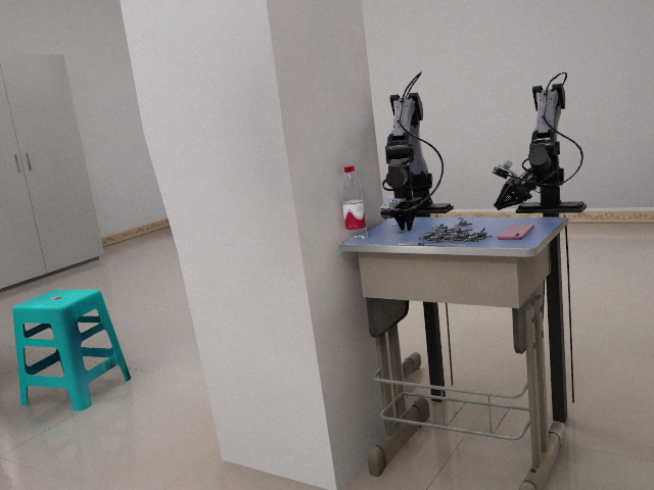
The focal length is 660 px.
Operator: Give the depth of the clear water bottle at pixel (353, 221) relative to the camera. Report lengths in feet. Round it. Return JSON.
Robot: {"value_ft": 7}
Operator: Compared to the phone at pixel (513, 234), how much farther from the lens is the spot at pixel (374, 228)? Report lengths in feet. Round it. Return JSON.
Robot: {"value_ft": 1}
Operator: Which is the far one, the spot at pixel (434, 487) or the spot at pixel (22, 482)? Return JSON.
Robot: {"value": "spot at pixel (22, 482)"}
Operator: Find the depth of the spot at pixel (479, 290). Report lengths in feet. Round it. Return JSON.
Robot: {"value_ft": 6}
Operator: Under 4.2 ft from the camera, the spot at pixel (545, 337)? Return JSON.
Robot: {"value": false}
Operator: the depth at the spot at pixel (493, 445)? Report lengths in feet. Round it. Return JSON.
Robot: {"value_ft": 7}
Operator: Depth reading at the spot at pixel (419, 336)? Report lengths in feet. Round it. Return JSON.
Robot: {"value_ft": 11}
